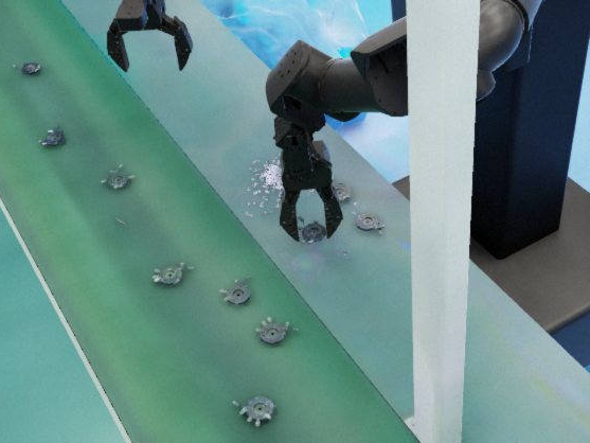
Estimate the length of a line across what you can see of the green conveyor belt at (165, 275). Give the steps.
True size: about 37.2 cm
Opposite edges: (80, 345), (237, 218)
Size in the image = sqrt((237 - 80)^2 + (345 - 218)^2) = 202 px
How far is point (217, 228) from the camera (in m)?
1.72
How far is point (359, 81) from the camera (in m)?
1.23
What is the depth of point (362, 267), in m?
1.61
